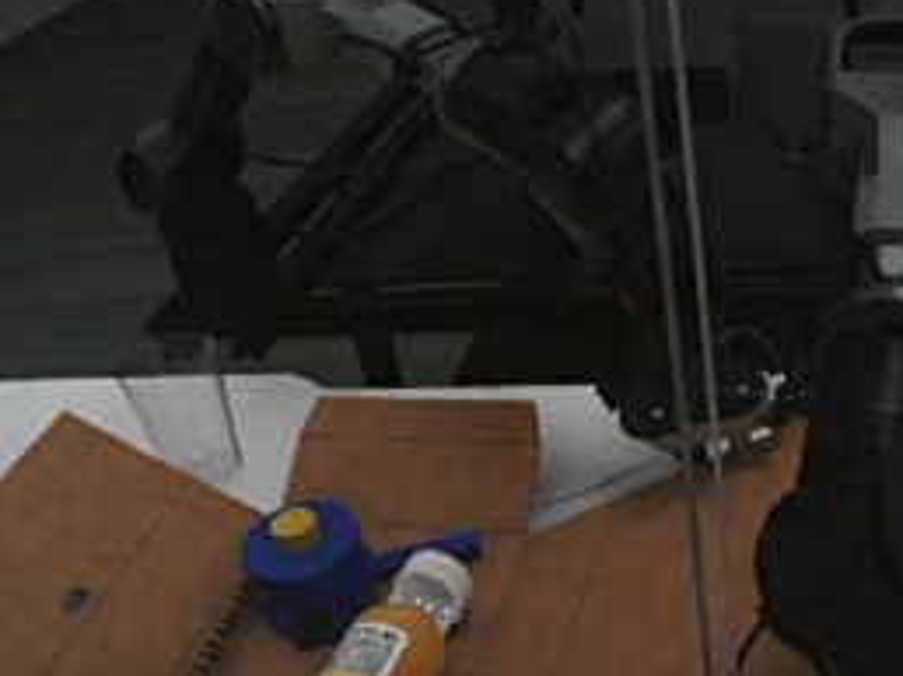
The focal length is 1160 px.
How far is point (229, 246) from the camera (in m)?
0.93
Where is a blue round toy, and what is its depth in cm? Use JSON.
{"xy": [320, 565], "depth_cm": 61.8}
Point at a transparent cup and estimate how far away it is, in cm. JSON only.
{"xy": [197, 401], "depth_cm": 72.8}
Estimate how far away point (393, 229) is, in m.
1.13
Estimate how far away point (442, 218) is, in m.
1.14
